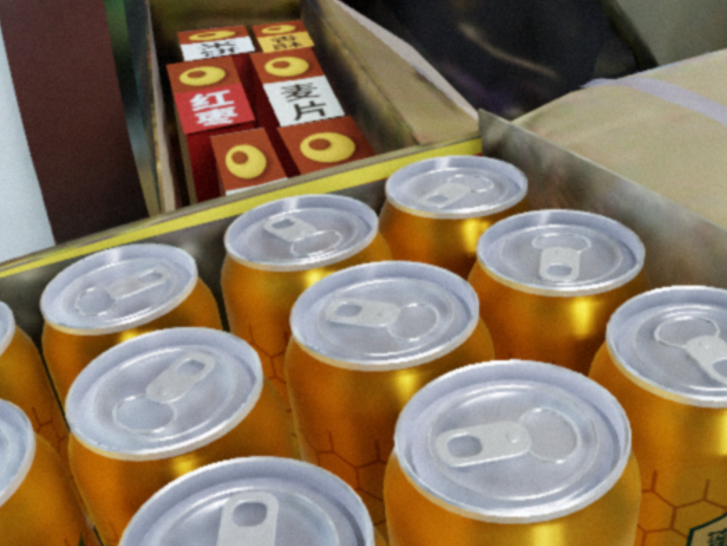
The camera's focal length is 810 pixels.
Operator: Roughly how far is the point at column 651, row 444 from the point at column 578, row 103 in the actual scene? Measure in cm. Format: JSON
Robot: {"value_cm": 19.4}
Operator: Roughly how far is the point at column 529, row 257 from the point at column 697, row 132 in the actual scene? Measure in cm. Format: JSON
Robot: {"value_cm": 10.2}
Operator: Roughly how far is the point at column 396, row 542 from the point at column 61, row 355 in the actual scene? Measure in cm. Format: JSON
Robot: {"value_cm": 13.2}
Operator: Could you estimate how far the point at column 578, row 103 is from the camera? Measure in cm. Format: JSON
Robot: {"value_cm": 34.8}
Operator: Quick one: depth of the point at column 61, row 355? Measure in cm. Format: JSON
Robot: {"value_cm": 25.5}
